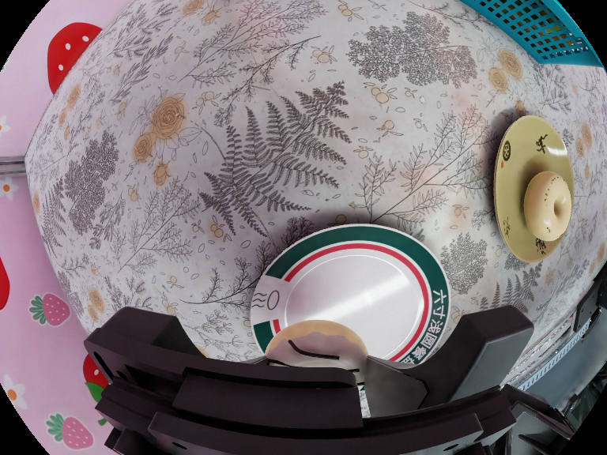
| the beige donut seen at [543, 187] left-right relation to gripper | right |
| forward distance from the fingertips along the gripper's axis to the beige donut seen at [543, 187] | 43 mm |
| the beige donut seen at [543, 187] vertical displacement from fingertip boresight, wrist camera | up 121 mm |
